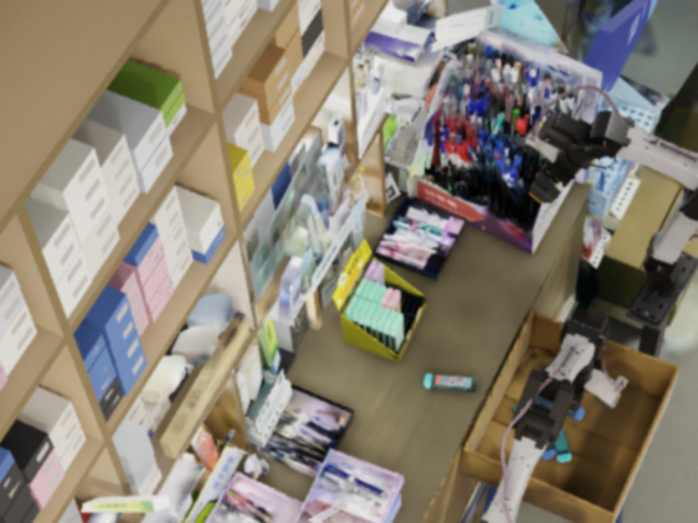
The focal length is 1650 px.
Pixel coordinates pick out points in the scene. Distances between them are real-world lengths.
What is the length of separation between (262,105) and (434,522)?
1091 mm

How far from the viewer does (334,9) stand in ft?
10.082

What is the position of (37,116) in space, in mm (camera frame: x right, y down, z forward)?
(-425, -198, 2247)

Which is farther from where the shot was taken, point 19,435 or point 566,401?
point 566,401

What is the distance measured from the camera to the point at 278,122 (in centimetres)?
303.0

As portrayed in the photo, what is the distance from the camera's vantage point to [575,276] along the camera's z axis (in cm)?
415.7

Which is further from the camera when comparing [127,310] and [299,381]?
[299,381]

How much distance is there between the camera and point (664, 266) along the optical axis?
3556 mm

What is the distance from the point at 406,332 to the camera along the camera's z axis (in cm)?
364.8

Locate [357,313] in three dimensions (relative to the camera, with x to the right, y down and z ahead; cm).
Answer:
(1.9, 11.2, 353.9)

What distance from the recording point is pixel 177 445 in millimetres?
3109

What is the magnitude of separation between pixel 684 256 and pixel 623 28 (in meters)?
0.548

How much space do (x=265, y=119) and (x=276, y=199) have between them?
1.153 ft

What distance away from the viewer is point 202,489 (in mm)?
3386

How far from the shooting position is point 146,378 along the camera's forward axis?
2825mm

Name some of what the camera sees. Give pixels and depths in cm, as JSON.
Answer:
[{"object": "yellow display stand", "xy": [353, 334], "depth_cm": 359.2}, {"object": "dark pen tray", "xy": [290, 417], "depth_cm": 353.5}, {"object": "black pen tray", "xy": [404, 254], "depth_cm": 374.7}]

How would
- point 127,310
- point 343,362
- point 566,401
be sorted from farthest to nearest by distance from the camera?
point 343,362 → point 566,401 → point 127,310

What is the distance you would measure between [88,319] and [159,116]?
346mm
